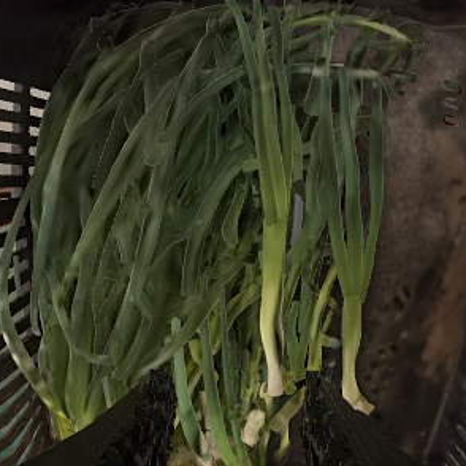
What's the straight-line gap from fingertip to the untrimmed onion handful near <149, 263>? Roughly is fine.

16 cm.

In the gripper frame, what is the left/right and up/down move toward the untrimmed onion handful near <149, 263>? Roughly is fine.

Left by 6 cm, down by 3 cm.

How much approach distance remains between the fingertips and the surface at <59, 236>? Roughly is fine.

15 cm.

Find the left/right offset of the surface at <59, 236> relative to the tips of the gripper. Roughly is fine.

Left by 13 cm.

